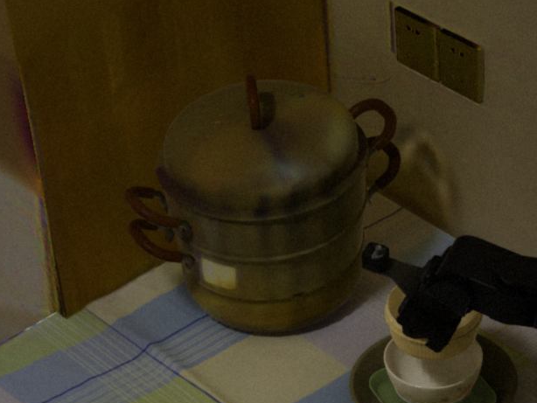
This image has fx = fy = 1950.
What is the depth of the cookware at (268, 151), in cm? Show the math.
Real span ≈ 26.1 cm
Opposite edges: (166, 134), (364, 168)
Apparent span = √((364 − 166)² + (168 − 134)²) = 201 px
Distance = focal length × real span / apparent span = 1950 × 26.1 / 201 = 253.2 cm
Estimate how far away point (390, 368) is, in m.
2.45
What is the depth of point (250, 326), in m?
2.58
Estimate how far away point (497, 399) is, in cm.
244.9
